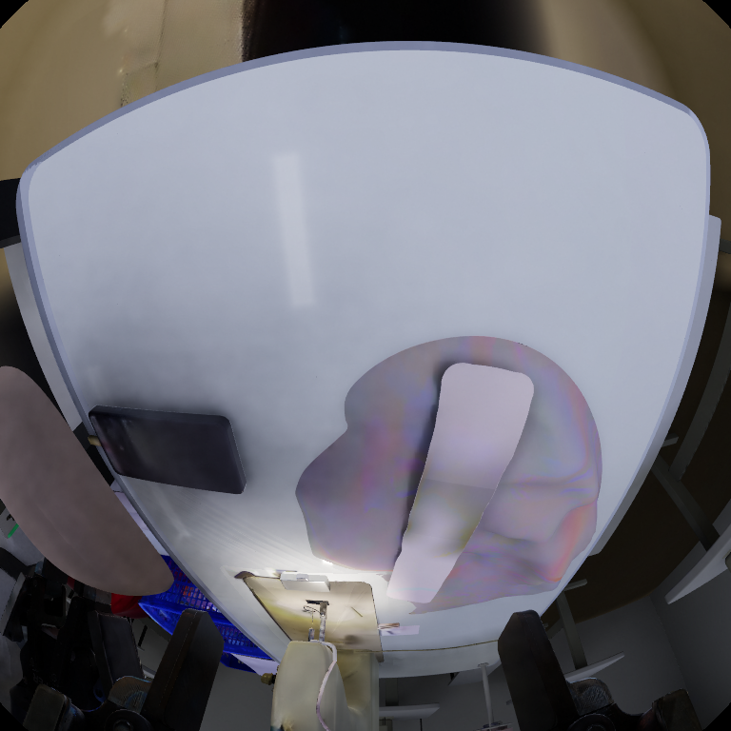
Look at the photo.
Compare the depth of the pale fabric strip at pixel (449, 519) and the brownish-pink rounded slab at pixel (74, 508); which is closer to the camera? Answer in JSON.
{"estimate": "brownish-pink rounded slab"}
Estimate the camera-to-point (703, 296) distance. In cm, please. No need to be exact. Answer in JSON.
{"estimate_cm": 47}
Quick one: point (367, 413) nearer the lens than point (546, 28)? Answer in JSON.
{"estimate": true}
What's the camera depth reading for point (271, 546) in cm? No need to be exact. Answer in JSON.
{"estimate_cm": 33}
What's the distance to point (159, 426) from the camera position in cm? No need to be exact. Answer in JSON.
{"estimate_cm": 24}
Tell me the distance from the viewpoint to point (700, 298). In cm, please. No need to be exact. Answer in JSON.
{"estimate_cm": 47}
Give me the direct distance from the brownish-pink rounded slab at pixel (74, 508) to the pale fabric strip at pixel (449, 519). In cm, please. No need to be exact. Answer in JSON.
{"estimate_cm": 25}
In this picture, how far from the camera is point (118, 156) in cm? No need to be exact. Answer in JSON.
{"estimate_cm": 16}
